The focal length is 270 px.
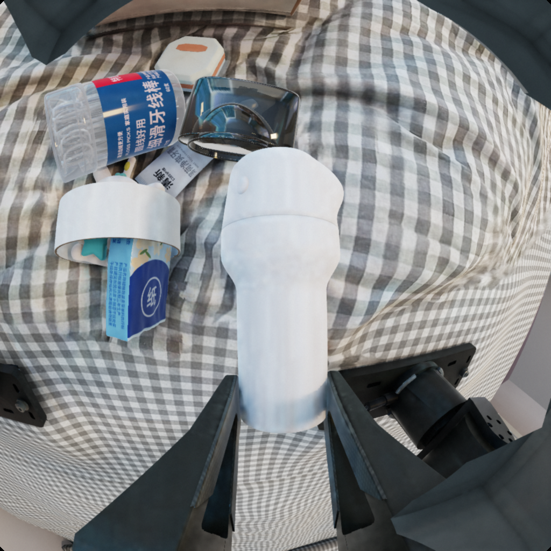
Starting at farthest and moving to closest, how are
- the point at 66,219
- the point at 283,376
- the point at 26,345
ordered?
the point at 26,345 > the point at 66,219 > the point at 283,376

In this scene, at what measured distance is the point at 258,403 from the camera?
0.268 ft

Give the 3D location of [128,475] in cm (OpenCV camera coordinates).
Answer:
(-22.3, 30.4, 28.1)

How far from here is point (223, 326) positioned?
18.2 centimetres

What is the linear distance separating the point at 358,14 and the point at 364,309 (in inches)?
9.90

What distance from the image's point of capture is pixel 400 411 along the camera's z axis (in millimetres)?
202

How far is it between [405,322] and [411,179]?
12.1cm

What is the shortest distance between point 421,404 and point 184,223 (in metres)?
0.244

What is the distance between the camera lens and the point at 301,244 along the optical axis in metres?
0.081

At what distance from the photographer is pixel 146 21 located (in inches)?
5.53

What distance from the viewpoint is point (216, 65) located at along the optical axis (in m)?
0.157

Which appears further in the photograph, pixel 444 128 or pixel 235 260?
pixel 444 128

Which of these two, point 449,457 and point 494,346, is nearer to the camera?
point 449,457

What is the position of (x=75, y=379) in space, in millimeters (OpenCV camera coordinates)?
(-183, 95, 183)

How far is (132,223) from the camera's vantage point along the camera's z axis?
0.399 ft

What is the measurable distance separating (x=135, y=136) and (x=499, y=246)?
30.6cm

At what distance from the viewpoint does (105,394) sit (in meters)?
0.201

